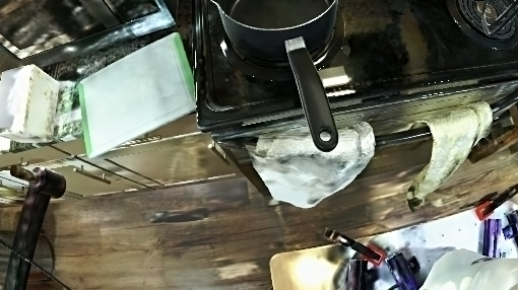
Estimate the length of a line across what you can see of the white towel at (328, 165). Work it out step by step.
Actual size ~ 22.3 cm
Edge pixels: (259, 175), (369, 160)
Apparent size = sqrt((369 - 259)**2 + (175 - 160)**2) = 111 px
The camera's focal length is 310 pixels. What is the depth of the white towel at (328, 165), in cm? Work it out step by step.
Distance from the camera = focal length * actual size / apparent size = 310 * 22.3 / 111 = 62.3 cm
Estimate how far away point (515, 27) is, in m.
0.51
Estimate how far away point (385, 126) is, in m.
0.64
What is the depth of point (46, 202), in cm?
27.2
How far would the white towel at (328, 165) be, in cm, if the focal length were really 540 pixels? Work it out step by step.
Distance from the camera = focal length * actual size / apparent size = 540 * 22.3 / 111 = 108.5 cm
